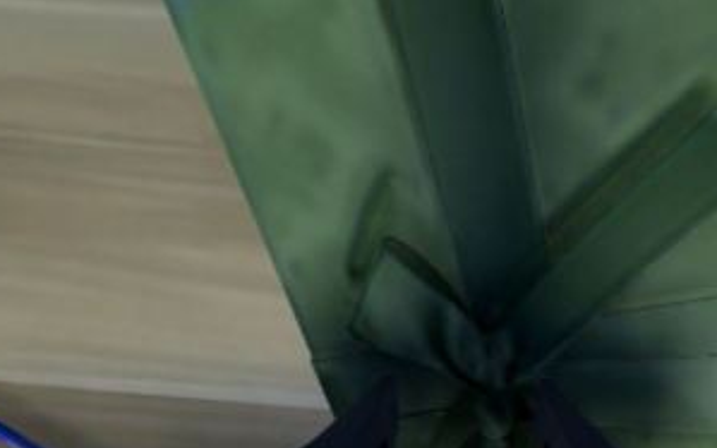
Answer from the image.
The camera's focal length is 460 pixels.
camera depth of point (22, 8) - 23.2 centimeters
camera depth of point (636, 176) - 9.0 centimeters
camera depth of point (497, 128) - 9.6 centimeters
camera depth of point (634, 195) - 8.7 centimeters
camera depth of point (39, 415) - 28.6 centimeters
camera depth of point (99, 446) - 28.3 centimeters
